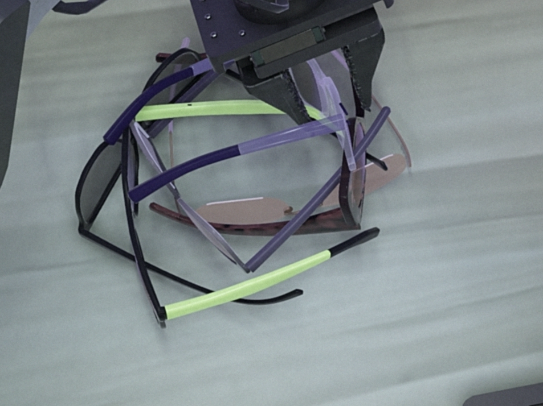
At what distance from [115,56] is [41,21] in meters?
0.054

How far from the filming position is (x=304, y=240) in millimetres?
1026

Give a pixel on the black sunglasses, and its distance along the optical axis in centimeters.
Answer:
(231, 293), 95.2 centimeters

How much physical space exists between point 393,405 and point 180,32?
0.911ft

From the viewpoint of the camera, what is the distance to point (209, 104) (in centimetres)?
102.2

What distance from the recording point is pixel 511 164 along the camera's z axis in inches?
41.11

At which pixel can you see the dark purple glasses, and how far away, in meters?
(232, 257), 0.955 meters

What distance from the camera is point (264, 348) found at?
1.001 m

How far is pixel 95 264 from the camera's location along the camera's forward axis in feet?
3.350

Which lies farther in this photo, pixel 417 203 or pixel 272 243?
pixel 417 203

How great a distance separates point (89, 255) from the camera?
102.4 centimetres

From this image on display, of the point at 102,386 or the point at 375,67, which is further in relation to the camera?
the point at 102,386

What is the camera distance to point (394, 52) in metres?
1.073

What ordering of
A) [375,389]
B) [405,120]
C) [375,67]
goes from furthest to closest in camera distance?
1. [405,120]
2. [375,389]
3. [375,67]

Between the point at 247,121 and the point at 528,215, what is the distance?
0.601 ft

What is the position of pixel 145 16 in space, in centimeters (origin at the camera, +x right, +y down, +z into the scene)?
(-8.1, -12.0, 108.3)

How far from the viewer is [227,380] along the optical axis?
994 mm

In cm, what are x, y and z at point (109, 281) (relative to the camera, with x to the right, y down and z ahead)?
(-9.7, 4.7, 101.7)

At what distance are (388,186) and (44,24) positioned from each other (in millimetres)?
245

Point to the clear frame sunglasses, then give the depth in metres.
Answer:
(313,82), 1.022 metres
